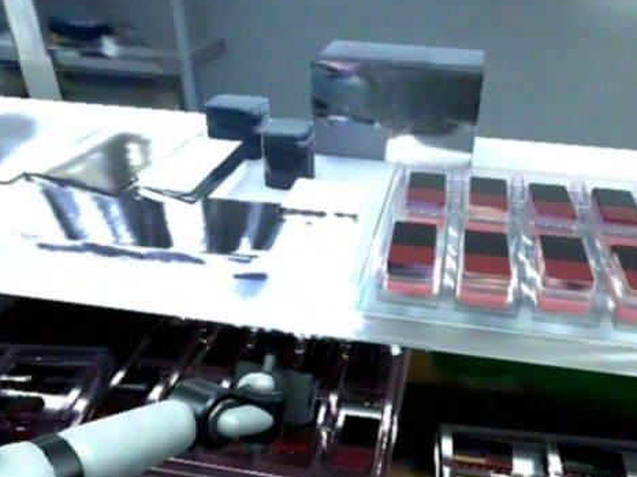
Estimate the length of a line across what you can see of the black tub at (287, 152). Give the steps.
True size: about 7.8 cm
Edges: (262, 154), (314, 152)
Apparent size = sqrt((314 - 262)^2 + (154 - 152)^2) = 52 px
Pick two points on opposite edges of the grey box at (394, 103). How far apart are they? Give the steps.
True size: about 27.3 cm
Edges: (310, 97), (479, 109)
Apparent size = sqrt((479 - 310)^2 + (109 - 97)^2) = 169 px
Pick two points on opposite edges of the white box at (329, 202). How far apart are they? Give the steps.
True size: about 11.2 cm
Edges: (284, 199), (367, 206)
Apparent size = sqrt((367 - 284)^2 + (206 - 199)^2) = 83 px
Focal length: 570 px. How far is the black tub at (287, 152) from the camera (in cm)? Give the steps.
Depth = focal length * true size / apparent size = 570 * 7.8 / 52 = 85.5 cm
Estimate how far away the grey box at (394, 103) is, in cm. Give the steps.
Depth = focal length * true size / apparent size = 570 * 27.3 / 169 = 92.1 cm
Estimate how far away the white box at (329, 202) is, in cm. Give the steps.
Depth = focal length * true size / apparent size = 570 * 11.2 / 83 = 76.9 cm
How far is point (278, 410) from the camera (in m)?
0.608
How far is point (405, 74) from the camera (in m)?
0.880
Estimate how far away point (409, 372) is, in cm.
112.9
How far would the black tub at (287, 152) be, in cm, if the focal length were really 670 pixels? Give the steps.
Depth = focal length * true size / apparent size = 670 * 7.8 / 52 = 100.5 cm
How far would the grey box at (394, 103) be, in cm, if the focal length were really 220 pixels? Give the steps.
Depth = focal length * true size / apparent size = 220 * 27.3 / 169 = 35.5 cm
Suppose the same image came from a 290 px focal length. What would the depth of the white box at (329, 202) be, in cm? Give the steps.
Depth = focal length * true size / apparent size = 290 * 11.2 / 83 = 39.1 cm
